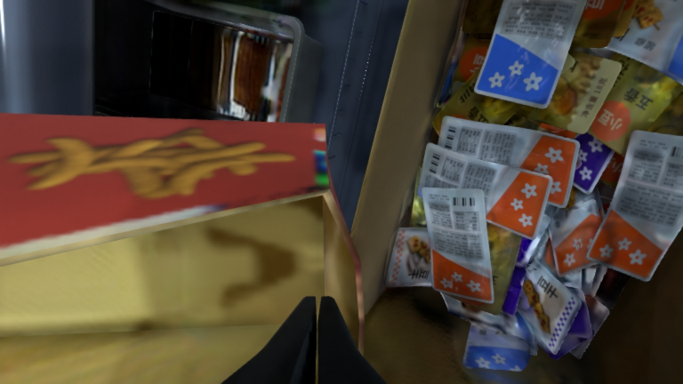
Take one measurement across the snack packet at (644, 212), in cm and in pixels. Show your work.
Physical size ≈ 12.1 cm
Edge pixels: (622, 272), (673, 135)
Apparent size = √((673 - 622)² + (272 - 135)²) = 146 px
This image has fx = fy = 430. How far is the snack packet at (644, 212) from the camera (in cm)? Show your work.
Distance = focal length × physical size / apparent size = 430 × 12.1 / 146 = 35.6 cm
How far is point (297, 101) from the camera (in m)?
0.487
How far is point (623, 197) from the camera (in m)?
0.359
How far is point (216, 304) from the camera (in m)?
0.150
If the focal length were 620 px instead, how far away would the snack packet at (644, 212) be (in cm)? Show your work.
Distance = focal length × physical size / apparent size = 620 × 12.1 / 146 = 51.4 cm
